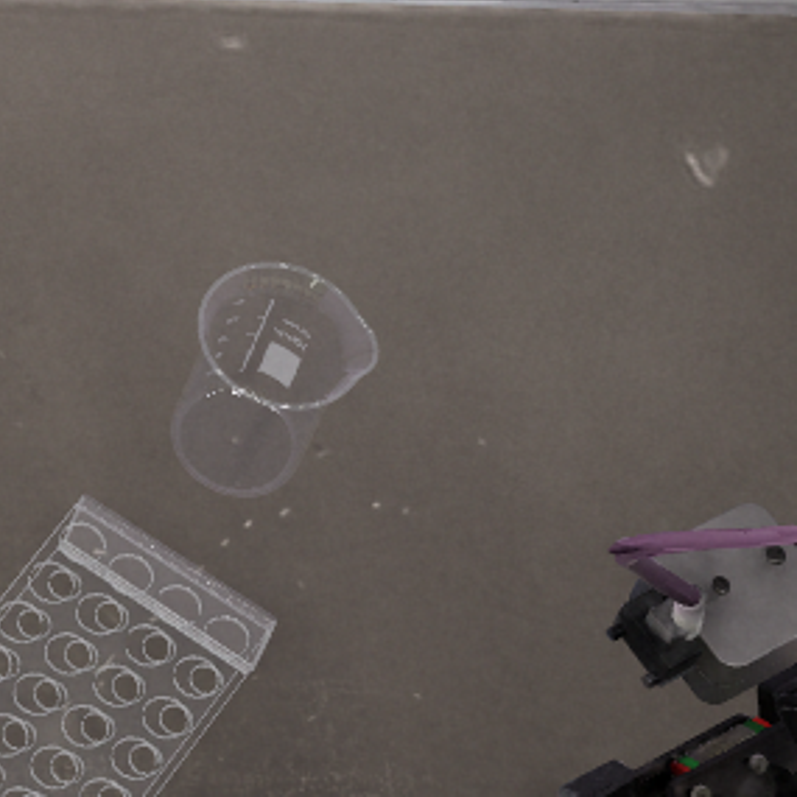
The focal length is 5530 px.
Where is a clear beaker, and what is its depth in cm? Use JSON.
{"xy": [278, 362], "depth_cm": 186.1}
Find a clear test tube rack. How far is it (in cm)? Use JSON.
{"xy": [96, 552], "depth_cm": 182.1}
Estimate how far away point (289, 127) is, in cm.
194.9
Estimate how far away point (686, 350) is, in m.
1.925
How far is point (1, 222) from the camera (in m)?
1.902
